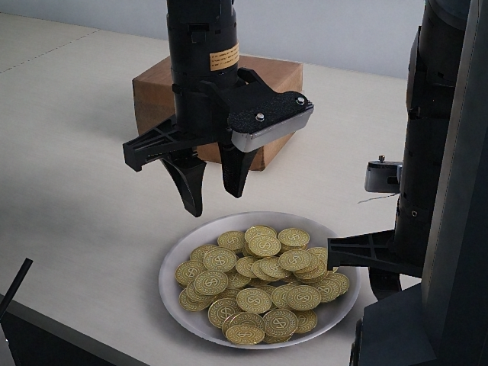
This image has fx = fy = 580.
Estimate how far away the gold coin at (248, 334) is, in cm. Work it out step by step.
Actual span ≈ 3.4 cm
Edge pixels: (225, 334), (264, 334)
Apparent span = 264 - 225 = 39 px
Distance = focal length · actual span / apparent span = 580 · 3.4 / 39 = 50.6 cm
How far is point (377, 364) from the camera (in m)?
0.239
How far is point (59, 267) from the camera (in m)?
0.620
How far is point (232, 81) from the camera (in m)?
0.480
